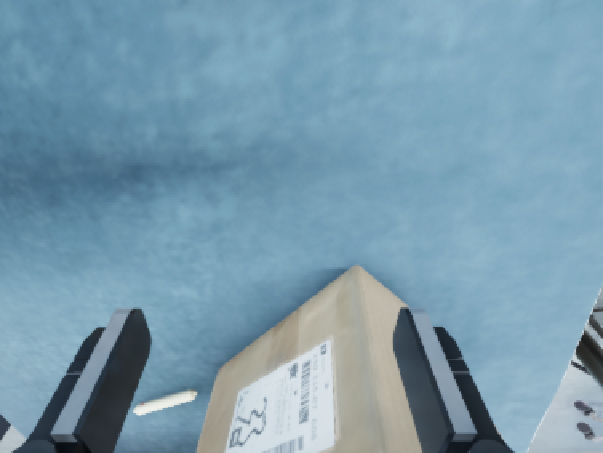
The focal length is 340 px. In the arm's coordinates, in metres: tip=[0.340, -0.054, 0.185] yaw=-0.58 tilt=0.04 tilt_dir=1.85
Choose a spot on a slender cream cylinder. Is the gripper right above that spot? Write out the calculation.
Slender cream cylinder: pixel (146, 407)
Where the gripper would land: (287, 144)
Offset right in the picture: about -0.174 m
Offset up in the picture: about -0.351 m
Picture right, in the arm's axes = (cos(yaw), sin(yaw)) = (cos(-0.58), sin(-0.58)) = (0.836, -0.548)
Picture up, in the arm's axes = (-sin(yaw), cos(yaw)) = (0.548, 0.836)
Move = offset right * picture right + offset up * picture up = -0.174 * (0.836, -0.548) + (-0.351) * (0.548, 0.836) = (-0.338, -0.198) m
Target = tip + move = (0.340, -0.054) + (-0.338, -0.198) = (0.002, -0.252) m
Length of the move = sqrt((-0.338)^2 + (-0.198)^2) = 0.392 m
Lined up (within 0.02 m)? 0.392 >= 0.02, so no
